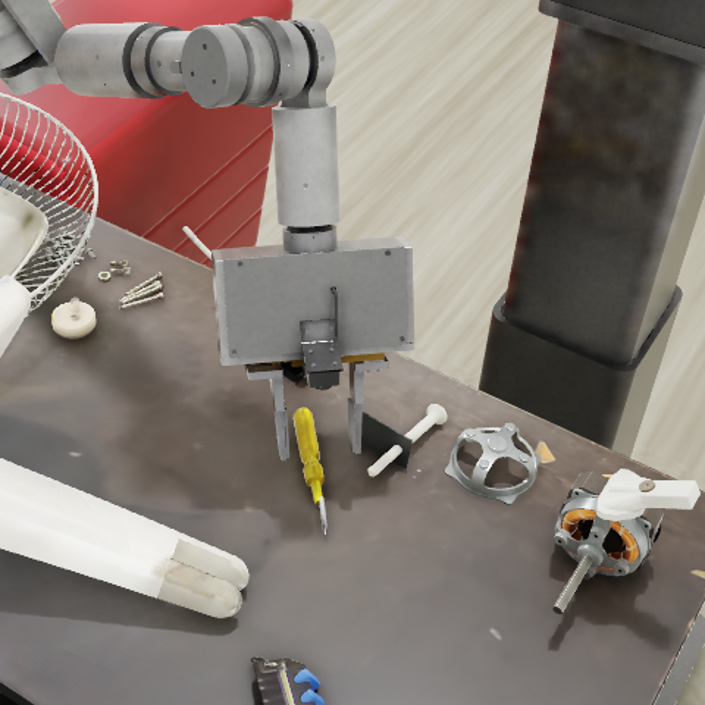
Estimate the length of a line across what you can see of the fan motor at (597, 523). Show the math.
Real span ≈ 7.5 cm
Edge pixels: (567, 497), (643, 562)
Span in the image = √((643 - 567)² + (562 - 497)²) = 100 px
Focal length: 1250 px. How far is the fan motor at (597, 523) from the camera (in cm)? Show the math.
Distance = focal length · real span / span in the image = 1250 · 7.5 / 100 = 93.8 cm
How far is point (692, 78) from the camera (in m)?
1.028
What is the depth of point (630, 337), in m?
1.233
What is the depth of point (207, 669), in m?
0.928
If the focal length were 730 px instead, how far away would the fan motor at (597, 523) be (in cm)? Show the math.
Distance = focal length · real span / span in the image = 730 · 7.5 / 100 = 54.8 cm
